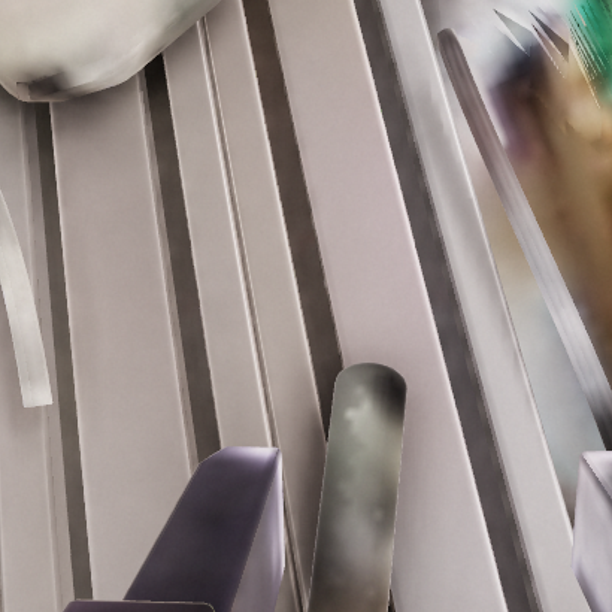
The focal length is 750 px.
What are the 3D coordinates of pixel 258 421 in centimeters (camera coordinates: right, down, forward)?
(-1.0, 2.6, 16.6)

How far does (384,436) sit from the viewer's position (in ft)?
0.48

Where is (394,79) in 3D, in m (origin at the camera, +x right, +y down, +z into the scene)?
(0.025, -0.062, 0.209)

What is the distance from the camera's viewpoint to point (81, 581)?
0.542ft

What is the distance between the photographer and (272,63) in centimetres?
21.4

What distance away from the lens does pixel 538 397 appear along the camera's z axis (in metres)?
0.28

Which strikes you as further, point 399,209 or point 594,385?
point 399,209

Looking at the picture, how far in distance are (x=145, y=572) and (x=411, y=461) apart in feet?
0.34

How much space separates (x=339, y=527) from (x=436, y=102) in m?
0.11

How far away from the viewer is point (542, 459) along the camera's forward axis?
0.520 feet

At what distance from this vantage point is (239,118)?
0.643 ft

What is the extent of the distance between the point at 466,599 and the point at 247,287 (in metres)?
0.09

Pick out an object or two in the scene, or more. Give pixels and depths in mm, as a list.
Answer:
- dark bar (350,535): 140 mm

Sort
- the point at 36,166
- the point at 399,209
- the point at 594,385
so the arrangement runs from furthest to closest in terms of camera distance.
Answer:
the point at 36,166 > the point at 399,209 > the point at 594,385

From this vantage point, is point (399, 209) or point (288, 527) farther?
point (399, 209)

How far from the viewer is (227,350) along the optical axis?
0.567 ft

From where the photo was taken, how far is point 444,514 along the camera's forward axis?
0.16m

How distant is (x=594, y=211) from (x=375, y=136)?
5.68 inches
